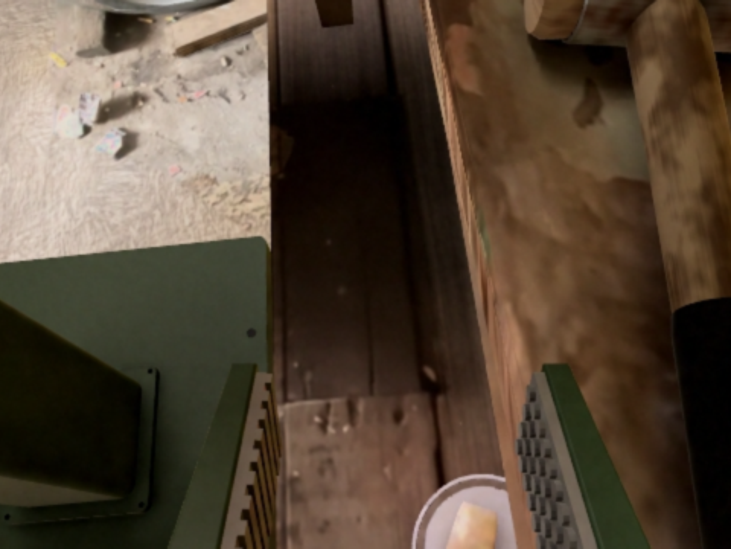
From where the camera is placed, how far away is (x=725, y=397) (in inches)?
7.63

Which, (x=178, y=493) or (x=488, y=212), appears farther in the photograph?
(x=178, y=493)

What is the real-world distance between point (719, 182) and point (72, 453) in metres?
0.621

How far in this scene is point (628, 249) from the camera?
0.820ft

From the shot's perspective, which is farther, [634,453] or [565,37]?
[565,37]

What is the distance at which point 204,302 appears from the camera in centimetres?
86.8

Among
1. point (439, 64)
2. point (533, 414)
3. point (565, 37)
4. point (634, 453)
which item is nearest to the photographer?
point (533, 414)

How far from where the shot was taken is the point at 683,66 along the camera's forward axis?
0.242 metres

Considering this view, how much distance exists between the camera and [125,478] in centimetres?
74.1

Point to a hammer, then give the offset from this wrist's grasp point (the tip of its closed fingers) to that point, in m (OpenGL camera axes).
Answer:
[672,52], offset (0.114, 0.113, -0.123)

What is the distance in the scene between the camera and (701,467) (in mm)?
195

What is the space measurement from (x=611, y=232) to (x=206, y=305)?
0.693 meters

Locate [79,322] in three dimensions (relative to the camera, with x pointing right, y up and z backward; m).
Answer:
(-0.393, -0.066, -0.871)

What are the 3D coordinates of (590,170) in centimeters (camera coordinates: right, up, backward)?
(9.5, 4.4, -26.5)

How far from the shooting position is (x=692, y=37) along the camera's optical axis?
246mm

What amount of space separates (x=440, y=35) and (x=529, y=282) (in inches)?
5.34

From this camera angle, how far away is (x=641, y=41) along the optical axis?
257 mm

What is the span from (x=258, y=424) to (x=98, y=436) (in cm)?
65.8
